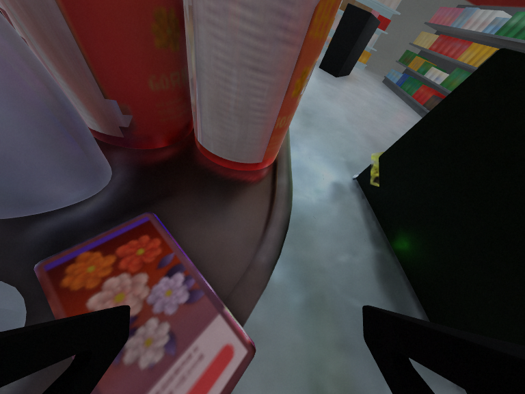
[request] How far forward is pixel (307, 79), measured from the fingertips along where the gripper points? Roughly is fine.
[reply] 7 centimetres.
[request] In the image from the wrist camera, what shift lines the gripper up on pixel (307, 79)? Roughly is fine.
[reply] Right 5 centimetres / up 17 centimetres.
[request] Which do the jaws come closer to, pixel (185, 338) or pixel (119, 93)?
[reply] Pixel (185, 338).
